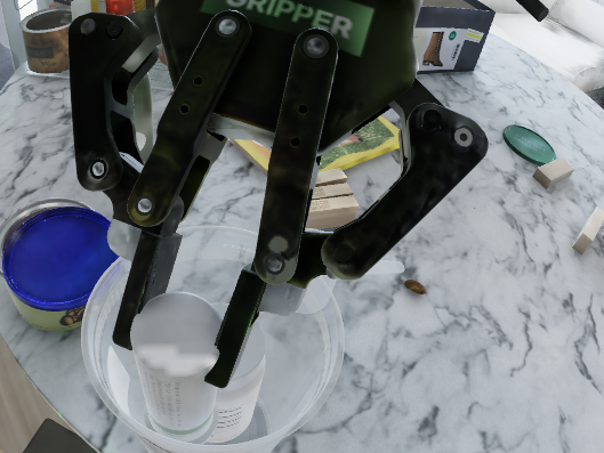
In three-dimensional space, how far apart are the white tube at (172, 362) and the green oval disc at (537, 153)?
~62.7 cm.

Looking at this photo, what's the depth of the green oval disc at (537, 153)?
~62.1 cm.

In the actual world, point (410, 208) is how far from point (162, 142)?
~7.1 cm.

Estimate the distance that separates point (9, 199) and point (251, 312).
~38.5 cm.

